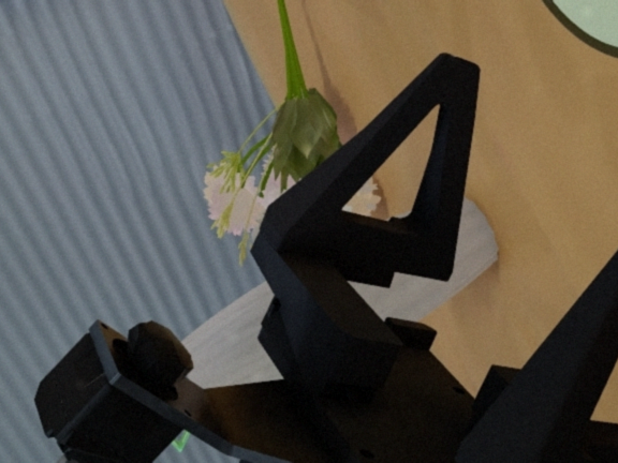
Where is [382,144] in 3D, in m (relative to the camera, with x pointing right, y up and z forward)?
(0.022, 0.027, 0.291)

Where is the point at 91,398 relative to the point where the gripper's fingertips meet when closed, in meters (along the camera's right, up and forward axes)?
(-0.047, -0.014, 0.104)

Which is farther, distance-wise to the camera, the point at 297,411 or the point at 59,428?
the point at 297,411

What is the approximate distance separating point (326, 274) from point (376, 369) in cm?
4.1

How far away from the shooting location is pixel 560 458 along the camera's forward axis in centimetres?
19.5

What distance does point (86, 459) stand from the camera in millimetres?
220

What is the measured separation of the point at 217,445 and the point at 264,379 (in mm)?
359

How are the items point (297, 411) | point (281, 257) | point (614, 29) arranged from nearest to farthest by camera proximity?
point (614, 29)
point (297, 411)
point (281, 257)

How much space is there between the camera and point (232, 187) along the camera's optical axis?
78.8 centimetres

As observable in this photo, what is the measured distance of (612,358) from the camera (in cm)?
20.1

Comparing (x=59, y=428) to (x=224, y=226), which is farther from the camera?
(x=224, y=226)

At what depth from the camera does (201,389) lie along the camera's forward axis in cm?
25.4

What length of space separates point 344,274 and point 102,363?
0.355ft

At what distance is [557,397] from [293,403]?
3.62 inches

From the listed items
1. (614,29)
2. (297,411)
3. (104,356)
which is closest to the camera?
(104,356)

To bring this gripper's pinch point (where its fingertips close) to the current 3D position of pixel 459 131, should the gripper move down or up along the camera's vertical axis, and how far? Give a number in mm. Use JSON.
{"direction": "up", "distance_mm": 55}

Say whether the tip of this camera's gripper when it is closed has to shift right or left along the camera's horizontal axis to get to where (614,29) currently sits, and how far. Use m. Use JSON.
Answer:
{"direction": "right", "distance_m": 0.079}

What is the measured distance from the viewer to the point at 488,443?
0.660 feet

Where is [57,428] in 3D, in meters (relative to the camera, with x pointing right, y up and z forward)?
(-0.057, -0.045, 0.217)

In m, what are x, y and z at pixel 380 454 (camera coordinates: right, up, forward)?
(0.018, -0.058, 0.246)

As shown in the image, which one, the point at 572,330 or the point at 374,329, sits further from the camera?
the point at 374,329

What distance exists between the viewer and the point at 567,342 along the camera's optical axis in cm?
20.1

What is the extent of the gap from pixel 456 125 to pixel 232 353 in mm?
319

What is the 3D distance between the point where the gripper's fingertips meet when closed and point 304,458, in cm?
13.5

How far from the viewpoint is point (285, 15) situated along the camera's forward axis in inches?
29.85

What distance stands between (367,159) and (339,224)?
23 millimetres

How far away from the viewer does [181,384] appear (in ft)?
0.801
